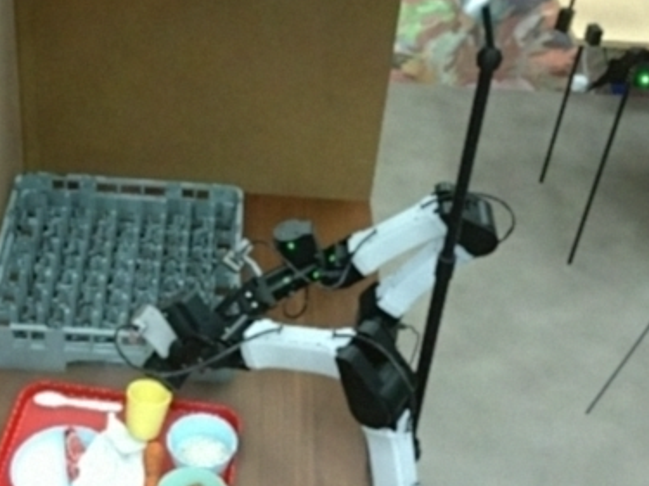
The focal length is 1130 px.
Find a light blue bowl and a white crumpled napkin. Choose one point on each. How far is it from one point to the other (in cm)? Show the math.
Light blue bowl: pixel (186, 426), depth ≈ 200.9 cm
White crumpled napkin: pixel (108, 459), depth ≈ 194.6 cm
Offset across the image ≈ 14.0 cm
Depth offset = 200.9 − 194.6 = 6.3 cm
Distance = √(offset across the image² + depth offset²) = √(14.0² + 6.3²) = 15.4 cm
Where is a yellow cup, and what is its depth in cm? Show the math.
Location: (139, 412)
Opposite edges: (146, 439), (150, 380)
Size in pixels = √((150 − 146)² + (439 − 380)²) = 59 px
Real size ≈ 10.4 cm
Depth = focal length × real size / size in pixels = 1130 × 10.4 / 59 = 199.2 cm
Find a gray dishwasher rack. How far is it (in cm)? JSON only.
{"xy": [63, 353], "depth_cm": 211.5}
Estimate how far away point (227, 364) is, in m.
1.685
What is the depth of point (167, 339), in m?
1.828
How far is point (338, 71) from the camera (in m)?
2.412
